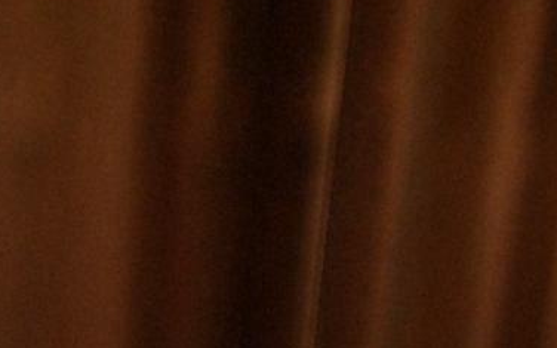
Along the camera's viewing axis, the spot at 428,205 is 35.1 centimeters out.
The distance from the camera to the spot at 160,188 is 31.7 centimeters.
Measured from the camera, the spot at 520,30 is 34.4 centimeters away.
Seen from the camera, the spot at 18,256 lies at a depth of 30.5 centimeters.
